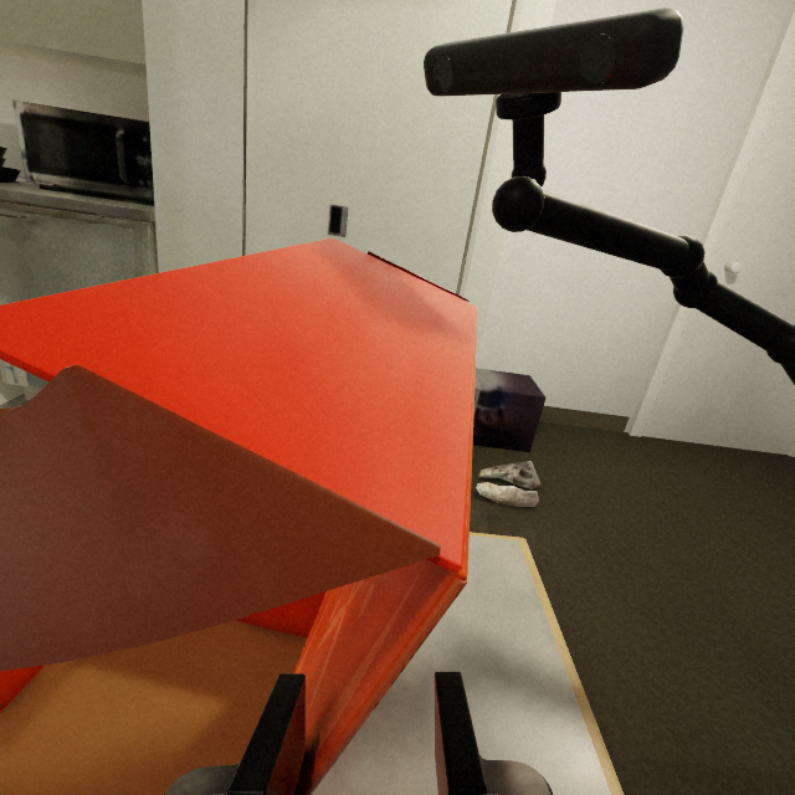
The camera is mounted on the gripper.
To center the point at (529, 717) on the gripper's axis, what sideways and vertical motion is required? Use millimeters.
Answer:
right by 106 mm and down by 149 mm
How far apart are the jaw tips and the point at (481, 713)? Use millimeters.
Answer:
280 mm
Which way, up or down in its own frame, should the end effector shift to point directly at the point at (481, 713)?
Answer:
down
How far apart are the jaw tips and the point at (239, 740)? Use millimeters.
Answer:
249 mm
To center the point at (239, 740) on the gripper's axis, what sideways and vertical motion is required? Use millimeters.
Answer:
left by 95 mm and down by 135 mm
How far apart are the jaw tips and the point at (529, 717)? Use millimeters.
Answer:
296 mm
